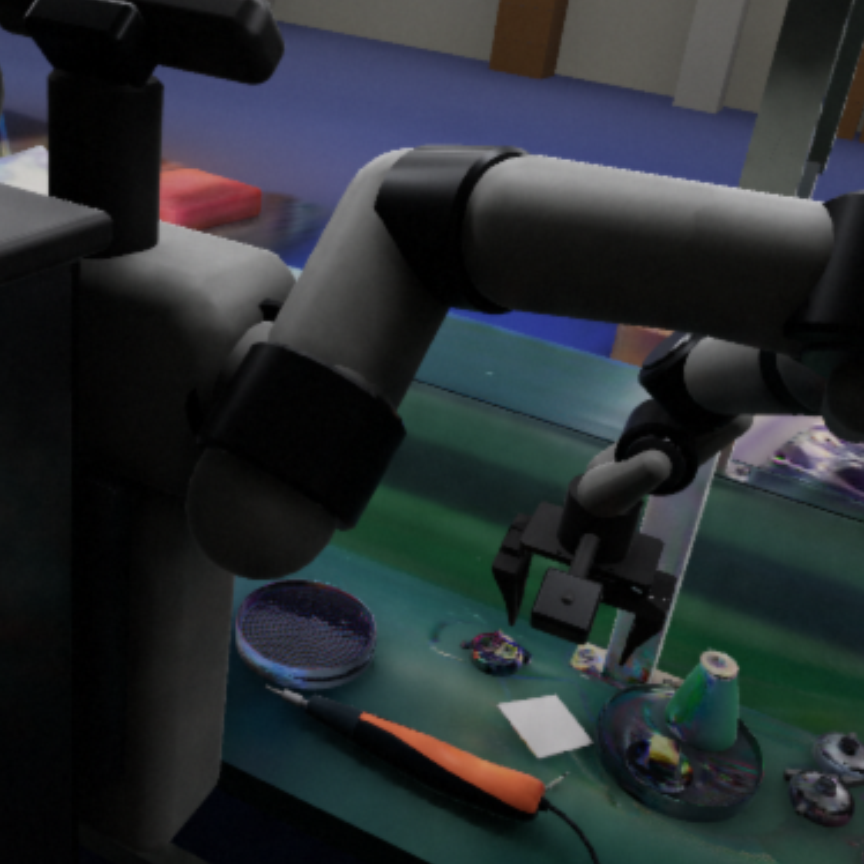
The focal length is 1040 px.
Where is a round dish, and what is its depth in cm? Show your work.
Position in the image: (340, 631)
Edge pixels: (236, 634), (375, 634)
Apparent span = 375 − 236 = 139 px
Actual span ≈ 12.9 cm
Depth = focal length × actual span / apparent span = 1040 × 12.9 / 139 = 96.5 cm
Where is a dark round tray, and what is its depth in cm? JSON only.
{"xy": [627, 719], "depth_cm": 90.6}
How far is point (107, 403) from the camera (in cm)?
57.3
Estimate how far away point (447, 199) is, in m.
0.52
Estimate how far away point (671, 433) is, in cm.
71.6
